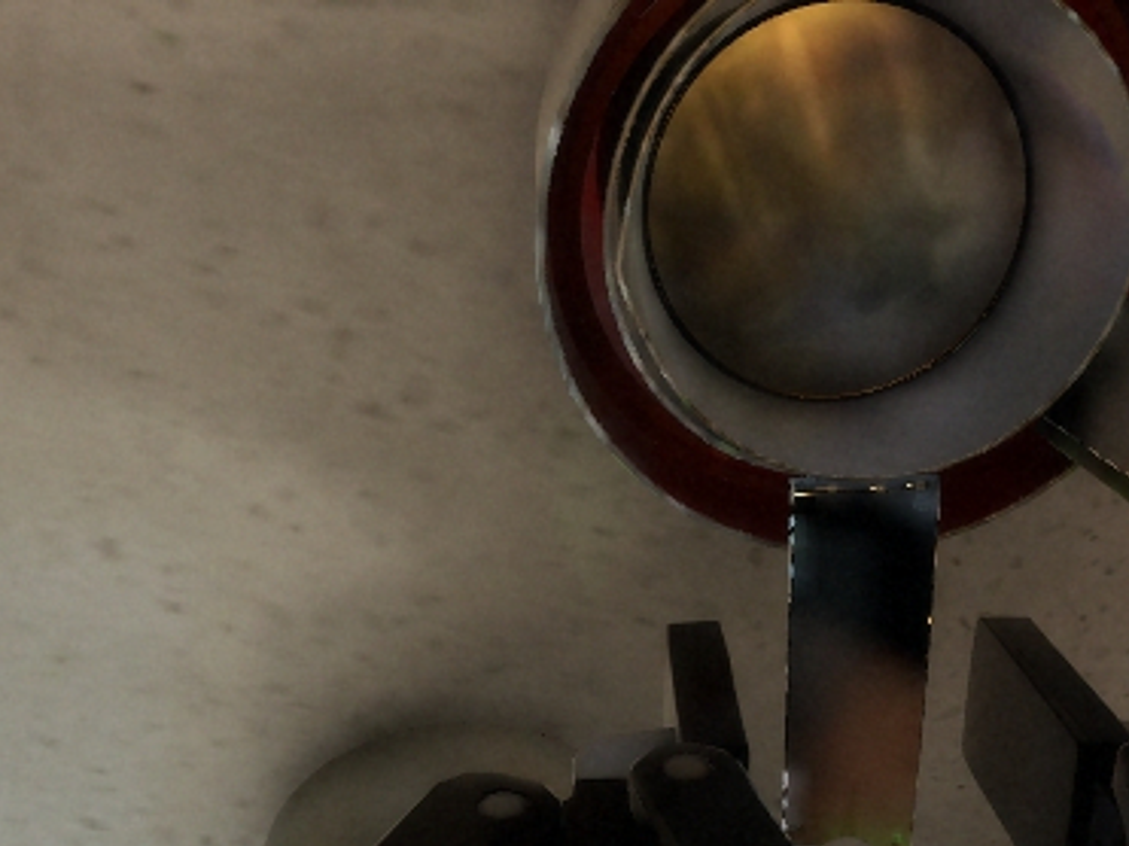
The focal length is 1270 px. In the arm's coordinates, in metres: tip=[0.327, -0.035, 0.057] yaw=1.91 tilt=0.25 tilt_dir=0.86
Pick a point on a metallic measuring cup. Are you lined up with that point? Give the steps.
Metallic measuring cup: pixel (768, 251)
Going straight down, the gripper lands at: (740, 477)
Offset right in the image ≈ -0.007 m (as if seen from straight overhead; perspective puts the point's pixel right of the landing spot)
Offset up in the image ≈ 0.051 m
Image right, in the arm's axes = (cos(yaw), sin(yaw)) = (cos(1.91), sin(1.91)) = (-0.333, 0.943)
Image up, in the arm's axes = (-sin(yaw), cos(yaw)) = (-0.943, -0.333)
Move = offset right × image right + offset up × image up = -0.007 × (-0.333, 0.943) + 0.051 × (-0.943, -0.333) = (-0.046, -0.024) m
New position = tip + move = (0.327, -0.035) + (-0.046, -0.024) = (0.281, -0.059) m
Distance to move = √((-0.046)² + (-0.024)²) = 0.052 m
Lined up (within 0.02 m)? 0.052 ≥ 0.02, so no
